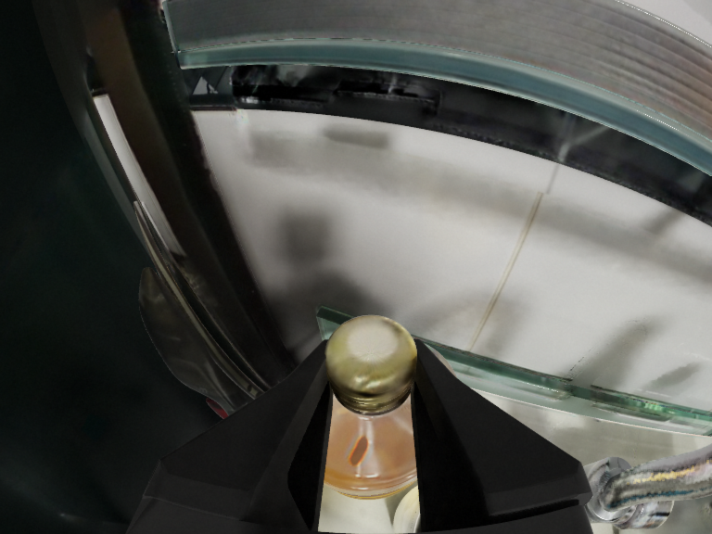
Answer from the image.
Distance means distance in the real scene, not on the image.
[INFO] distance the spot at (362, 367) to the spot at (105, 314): 14 inches
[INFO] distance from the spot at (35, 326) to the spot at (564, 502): 15 inches
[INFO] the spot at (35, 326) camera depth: 8 inches
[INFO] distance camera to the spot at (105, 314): 12 inches
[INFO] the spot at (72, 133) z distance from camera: 8 inches
